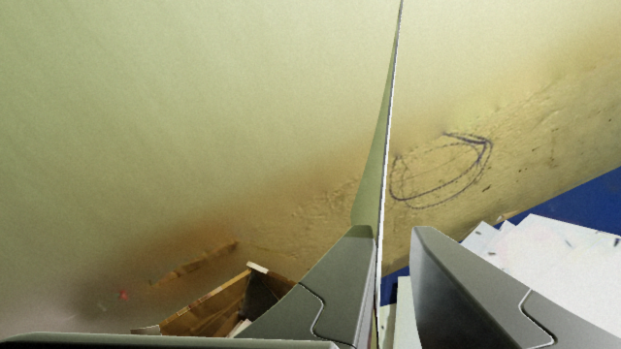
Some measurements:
Pixel [312, 175] lies at roughly 401 mm from the camera.
Of the two, the paper sheet @ [473, 240] and pixel [204, 130], the one nearest the camera is pixel [204, 130].
From the lens, pixel [450, 19] is about 346 mm away.
Measured from the camera, the farther of pixel [166, 211] and pixel [444, 300] is pixel [166, 211].
The depth at pixel [325, 324] is 63 mm.
Looking through the camera, pixel [142, 246] is about 389 mm away.
The distance of pixel [325, 324] from the paper sheet @ [473, 240] is about 487 mm.
